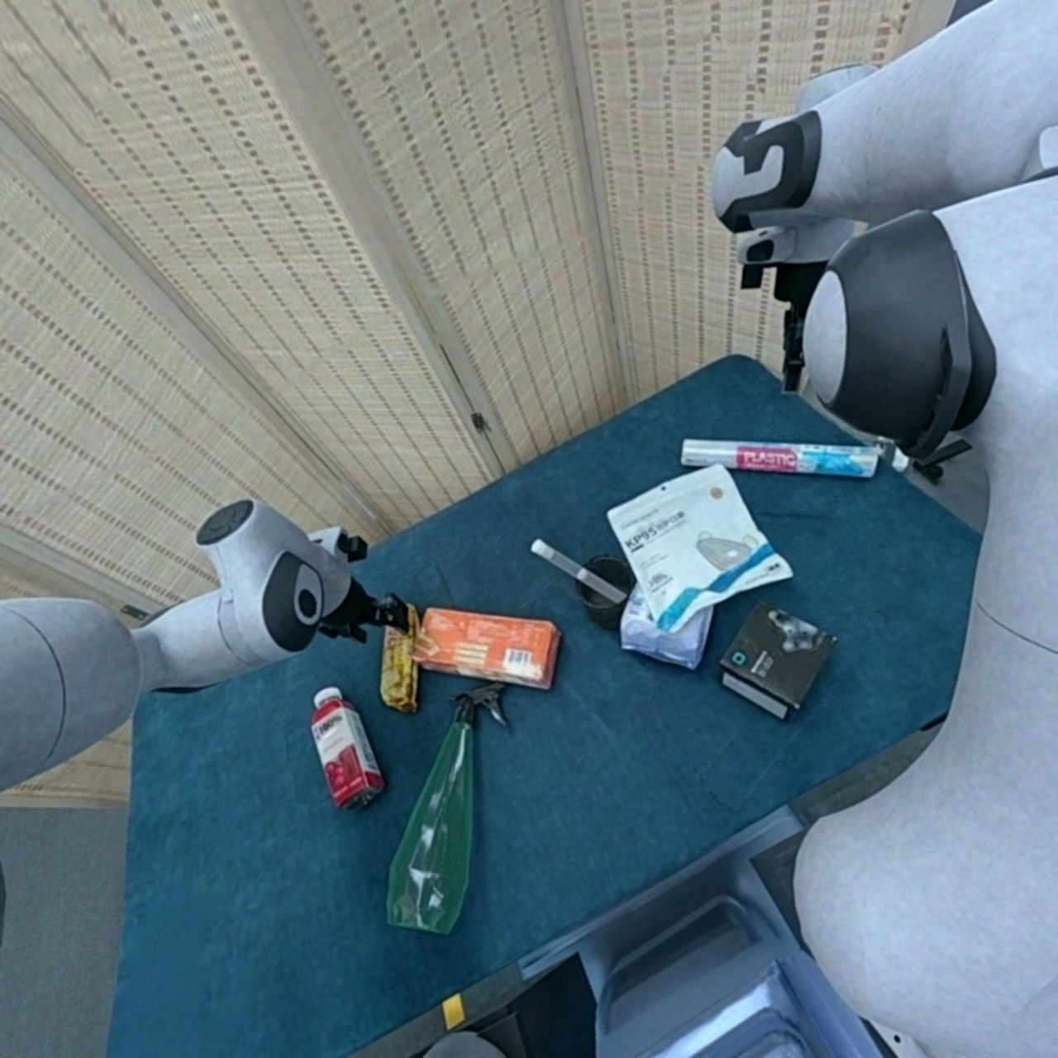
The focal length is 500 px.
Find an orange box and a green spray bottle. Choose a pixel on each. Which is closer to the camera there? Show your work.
Orange box: pixel (526, 663), depth ≈ 74.4 cm
Green spray bottle: pixel (432, 825), depth ≈ 63.6 cm
Compare the depths: 63.6 < 74.4
Closer: green spray bottle
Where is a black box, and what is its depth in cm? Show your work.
Position in the image: (776, 676)
Edge pixels: (750, 701), (797, 618)
Apparent span = sqrt((797 - 750)^2 + (701 - 618)^2) = 95 px
True span ≈ 12.6 cm
Distance = focal length * true span / apparent span = 500 * 12.6 / 95 = 66.3 cm
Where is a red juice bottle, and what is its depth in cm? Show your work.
Position in the image: (354, 773)
Edge pixels: (328, 695), (363, 805)
Apparent span = sqrt((363 - 328)^2 + (805 - 695)^2) = 115 px
True span ≈ 17.4 cm
Distance = focal length * true span / apparent span = 500 * 17.4 / 115 = 75.7 cm
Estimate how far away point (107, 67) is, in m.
0.56
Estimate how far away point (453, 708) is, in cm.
79.3
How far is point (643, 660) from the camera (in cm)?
75.2
